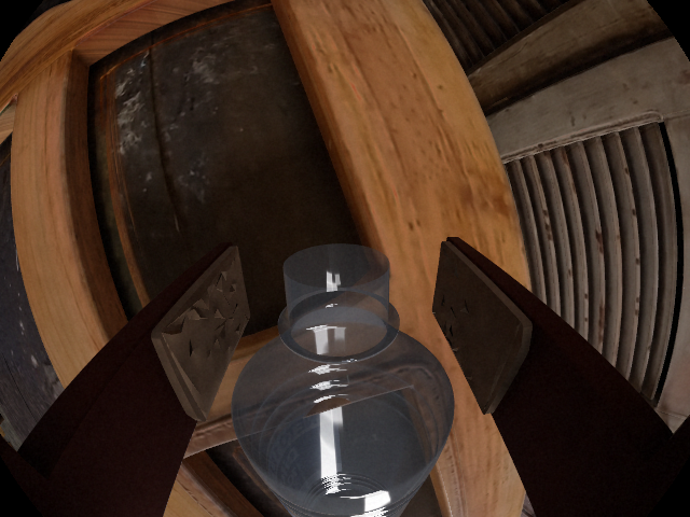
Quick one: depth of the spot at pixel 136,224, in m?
Roughly 0.156 m.

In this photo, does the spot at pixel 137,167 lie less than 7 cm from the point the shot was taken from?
No

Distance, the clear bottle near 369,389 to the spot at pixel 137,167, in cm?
Around 20.7 cm, point to point.

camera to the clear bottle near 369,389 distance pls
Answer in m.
About 0.060 m from the camera.

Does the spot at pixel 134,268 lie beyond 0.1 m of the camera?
Yes

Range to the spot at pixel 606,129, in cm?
Maybe 17.8 cm.

